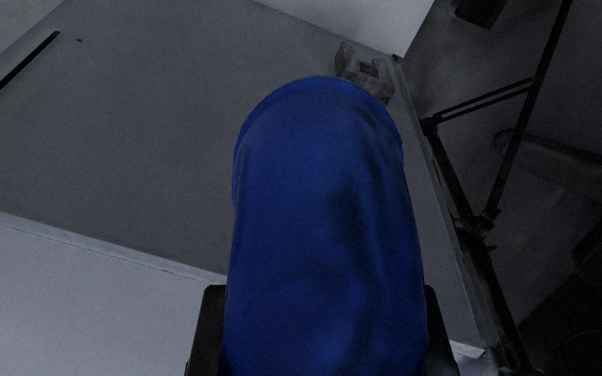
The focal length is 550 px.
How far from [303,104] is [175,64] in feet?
0.871

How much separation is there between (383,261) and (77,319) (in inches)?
8.33

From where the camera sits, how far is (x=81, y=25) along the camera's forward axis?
0.378 m

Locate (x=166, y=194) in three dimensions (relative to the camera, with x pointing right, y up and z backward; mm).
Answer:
(-68, -3, -276)

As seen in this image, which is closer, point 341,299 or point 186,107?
point 341,299

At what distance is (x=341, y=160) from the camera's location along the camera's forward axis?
0.125 metres

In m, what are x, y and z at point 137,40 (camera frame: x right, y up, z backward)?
(-0.117, 0.106, -0.393)

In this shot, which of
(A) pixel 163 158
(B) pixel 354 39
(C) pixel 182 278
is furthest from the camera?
(B) pixel 354 39

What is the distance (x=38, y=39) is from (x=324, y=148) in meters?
0.288

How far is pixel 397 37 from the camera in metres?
0.574

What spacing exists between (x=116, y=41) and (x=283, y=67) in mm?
137

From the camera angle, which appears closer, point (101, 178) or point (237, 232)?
point (237, 232)

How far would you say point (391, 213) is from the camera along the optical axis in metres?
0.122

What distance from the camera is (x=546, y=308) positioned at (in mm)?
1432

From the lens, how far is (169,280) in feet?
0.837

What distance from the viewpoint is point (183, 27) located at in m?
0.440

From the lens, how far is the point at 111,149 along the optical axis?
28.7 cm
